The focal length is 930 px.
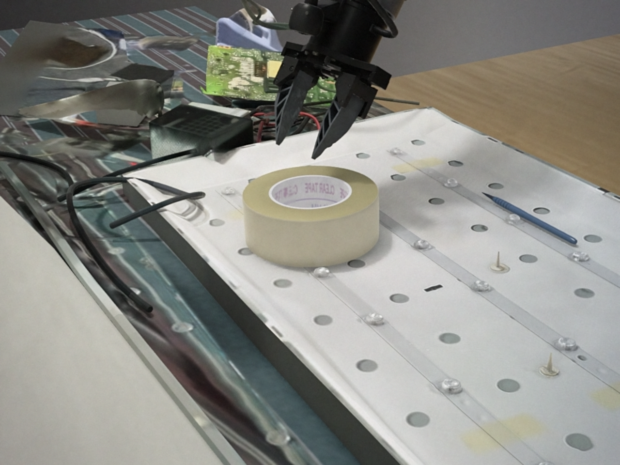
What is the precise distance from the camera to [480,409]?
0.675m

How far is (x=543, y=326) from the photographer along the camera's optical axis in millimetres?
771

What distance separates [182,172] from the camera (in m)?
1.068

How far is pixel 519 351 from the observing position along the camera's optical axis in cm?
74.0

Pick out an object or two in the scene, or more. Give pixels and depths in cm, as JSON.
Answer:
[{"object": "pale yellow tape roll", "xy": [287, 206], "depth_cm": 88.3}]

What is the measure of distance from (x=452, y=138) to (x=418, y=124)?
0.058m

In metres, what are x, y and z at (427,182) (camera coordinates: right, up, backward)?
(0.131, 0.056, -1.045)

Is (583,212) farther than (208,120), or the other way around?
(208,120)

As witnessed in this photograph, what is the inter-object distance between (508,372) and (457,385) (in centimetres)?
4.8

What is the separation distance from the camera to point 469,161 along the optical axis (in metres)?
1.095

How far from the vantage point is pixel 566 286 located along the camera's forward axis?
2.722ft

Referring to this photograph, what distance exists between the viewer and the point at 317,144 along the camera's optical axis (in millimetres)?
928

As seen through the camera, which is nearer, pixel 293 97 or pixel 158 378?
pixel 158 378

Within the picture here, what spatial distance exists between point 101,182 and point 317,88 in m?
0.430

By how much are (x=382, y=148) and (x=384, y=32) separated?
248 millimetres

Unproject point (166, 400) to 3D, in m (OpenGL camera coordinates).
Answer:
(-0.102, -0.119, -0.662)

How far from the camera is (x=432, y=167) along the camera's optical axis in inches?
42.63

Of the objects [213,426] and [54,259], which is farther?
[54,259]
